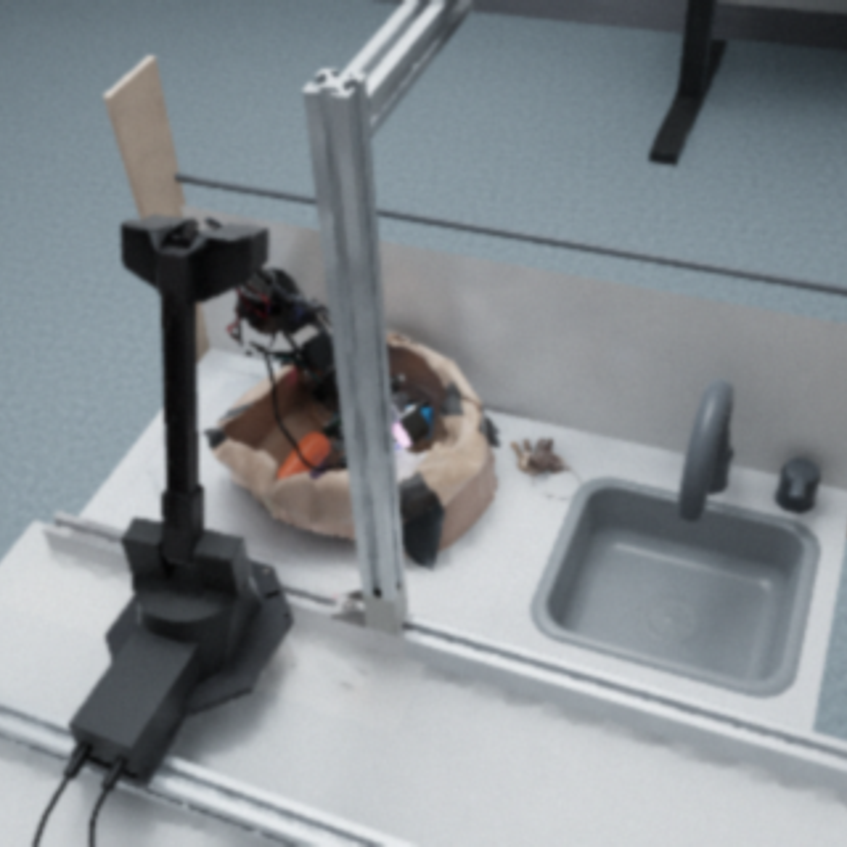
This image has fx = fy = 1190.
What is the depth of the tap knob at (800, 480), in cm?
114.6
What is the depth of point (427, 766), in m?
0.99
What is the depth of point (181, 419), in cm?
93.8
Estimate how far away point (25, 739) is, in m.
1.02
